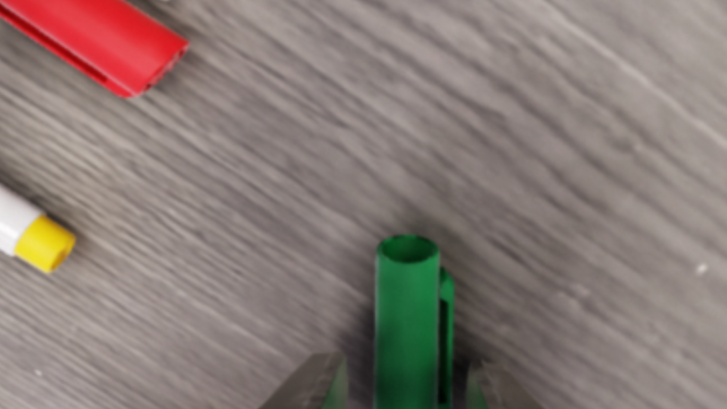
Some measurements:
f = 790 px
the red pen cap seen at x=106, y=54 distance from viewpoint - 124 millimeters.
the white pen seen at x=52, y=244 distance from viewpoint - 149 millimeters.
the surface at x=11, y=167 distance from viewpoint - 154 millimeters.
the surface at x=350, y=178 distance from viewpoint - 138 millimeters.
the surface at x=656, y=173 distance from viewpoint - 125 millimeters.
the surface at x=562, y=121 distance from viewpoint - 125 millimeters.
